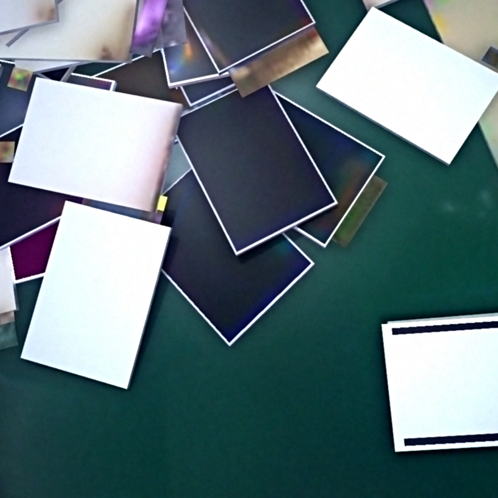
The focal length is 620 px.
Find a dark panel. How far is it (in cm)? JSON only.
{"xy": [264, 7], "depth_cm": 25.8}
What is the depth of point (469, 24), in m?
0.26
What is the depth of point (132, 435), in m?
0.23
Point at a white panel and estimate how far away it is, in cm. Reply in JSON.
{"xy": [120, 160], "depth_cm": 24.5}
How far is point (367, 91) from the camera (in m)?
0.26
